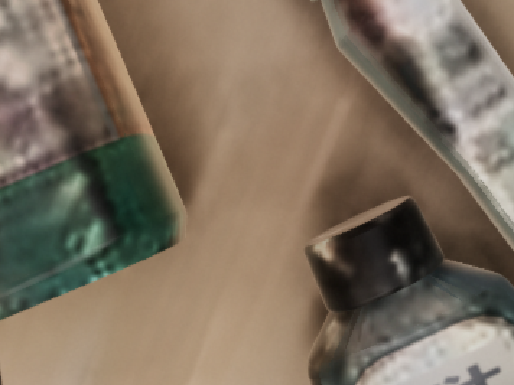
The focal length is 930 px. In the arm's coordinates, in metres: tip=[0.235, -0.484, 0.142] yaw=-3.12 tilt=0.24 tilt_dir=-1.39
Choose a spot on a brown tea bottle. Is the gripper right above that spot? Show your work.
Brown tea bottle: pixel (59, 160)
Where the gripper would land: (273, 261)
Offset right in the image ≈ -0.049 m
Offset up in the image ≈ 0.031 m
Image right, in the arm's axes = (cos(yaw), sin(yaw)) = (cos(-3.12), sin(-3.12)) = (-1.000, -0.022)
Image up, in the arm's axes = (-sin(yaw), cos(yaw)) = (0.022, -1.000)
Move = offset right × image right + offset up × image up = -0.049 × (-1.000, -0.022) + 0.031 × (0.022, -1.000) = (0.050, -0.030) m
New position = tip + move = (0.235, -0.484) + (0.050, -0.030) = (0.285, -0.514) m
Length of the move = √(0.050² + (-0.030)²) = 0.058 m
Lined up (within 0.02 m)? 0.058 ≥ 0.02, so no
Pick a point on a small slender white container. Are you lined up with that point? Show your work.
Small slender white container: pixel (400, 15)
Where the gripper would land: (273, 261)
Offset right in the image ≈ 0.034 m
Offset up in the image ≈ 0.067 m
Image right, in the arm's axes = (cos(yaw), sin(yaw)) = (cos(-3.12), sin(-3.12)) = (-1.000, -0.022)
Image up, in the arm's axes = (-sin(yaw), cos(yaw)) = (0.022, -1.000)
Move = offset right × image right + offset up × image up = 0.034 × (-1.000, -0.022) + 0.067 × (0.022, -1.000) = (-0.033, -0.068) m
New position = tip + move = (0.235, -0.484) + (-0.033, -0.068) = (0.202, -0.552) m
Length of the move = √((-0.033)² + (-0.068)²) = 0.076 m
Lined up (within 0.02 m)? 0.076 ≥ 0.02, so no
